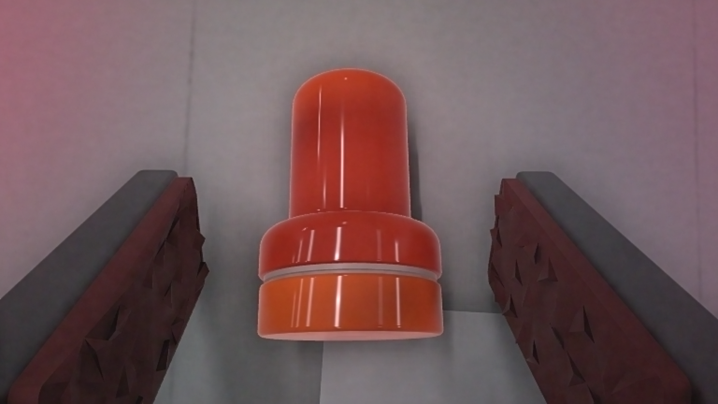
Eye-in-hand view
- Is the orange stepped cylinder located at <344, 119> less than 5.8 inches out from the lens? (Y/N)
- Y.
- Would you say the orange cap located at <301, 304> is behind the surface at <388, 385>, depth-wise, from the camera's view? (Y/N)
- N.
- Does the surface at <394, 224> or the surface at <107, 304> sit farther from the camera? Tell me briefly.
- The more distant is the surface at <394, 224>.
